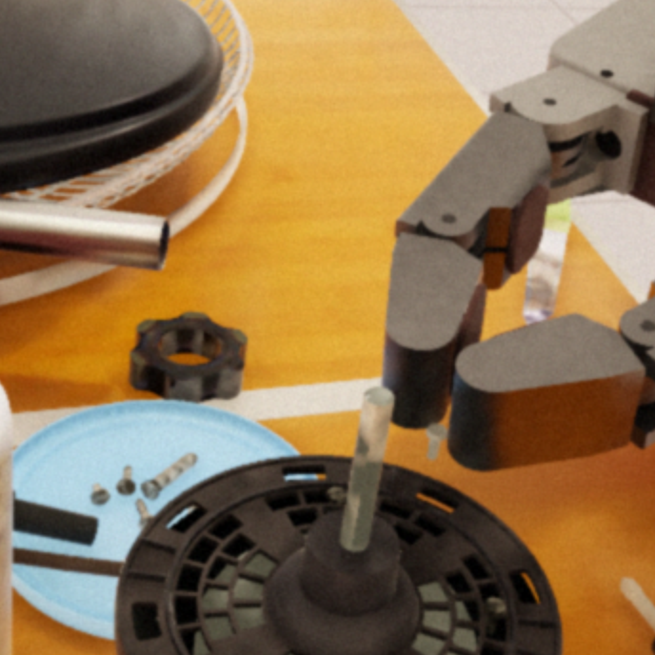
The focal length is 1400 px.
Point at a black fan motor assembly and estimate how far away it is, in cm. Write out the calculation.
Pixel: (200, 629)
Edge pixels: (122, 565), (540, 565)
Apparent span = 540 - 122 = 418 px
Physical span: about 12.4 cm
Depth = focal length * physical span / apparent span = 1400 * 12.4 / 418 = 41.5 cm
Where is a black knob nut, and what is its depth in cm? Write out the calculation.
Pixel: (172, 341)
Edge pixels: (133, 349), (245, 363)
Apparent span = sqrt((245 - 133)^2 + (363 - 349)^2) = 113 px
Physical span: about 4.9 cm
Depth = focal length * physical span / apparent span = 1400 * 4.9 / 113 = 60.7 cm
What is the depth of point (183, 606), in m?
0.442
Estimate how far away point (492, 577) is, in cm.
42.1
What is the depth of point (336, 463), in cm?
45.2
